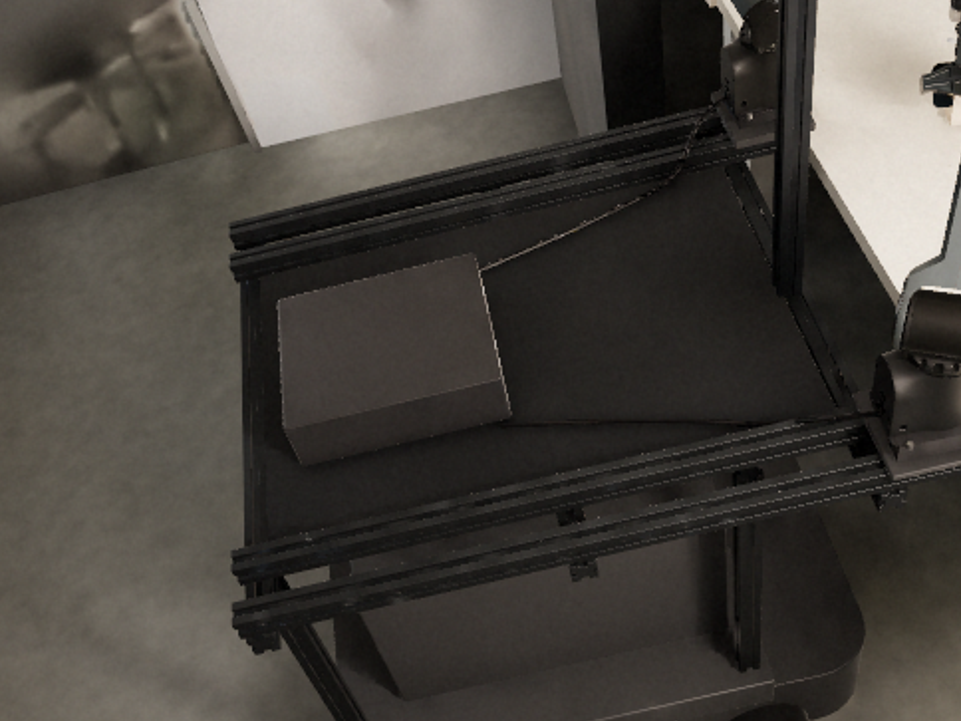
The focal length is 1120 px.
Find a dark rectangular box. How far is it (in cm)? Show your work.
Pixel: (431, 378)
Edges: (281, 384), (494, 334)
Size in pixels = √((494 - 281)² + (384 - 334)²) = 219 px
True size ≈ 26.0 cm
Depth = focal length × true size / size in pixels = 1120 × 26.0 / 219 = 133.0 cm
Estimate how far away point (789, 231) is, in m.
1.317
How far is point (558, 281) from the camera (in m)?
1.474
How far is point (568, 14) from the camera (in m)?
2.573
